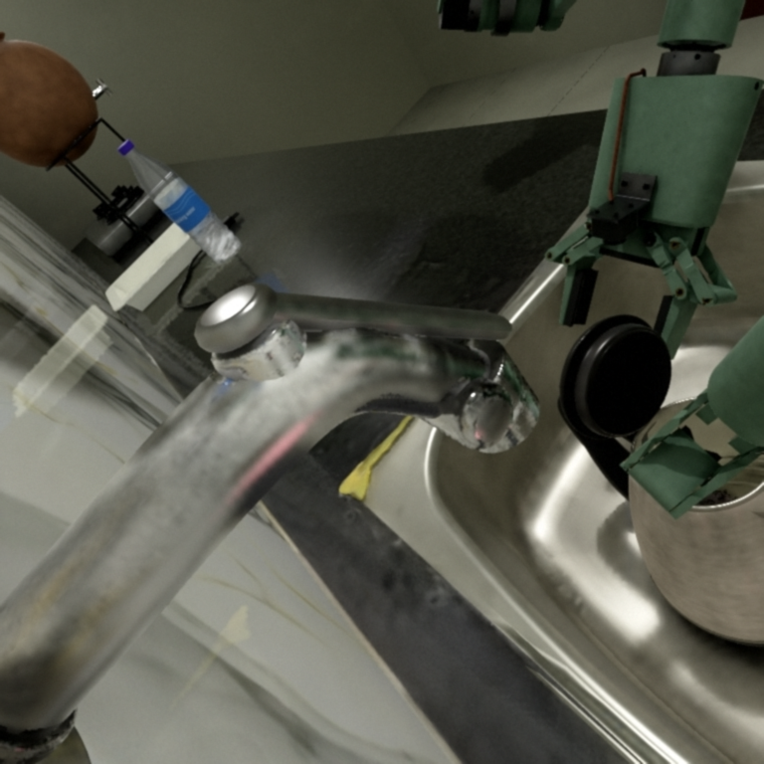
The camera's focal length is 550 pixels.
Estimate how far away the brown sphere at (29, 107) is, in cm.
148.1
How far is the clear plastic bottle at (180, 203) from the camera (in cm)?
114.6
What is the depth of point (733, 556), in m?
0.354
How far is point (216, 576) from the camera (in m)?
0.313
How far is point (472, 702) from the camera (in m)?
0.350
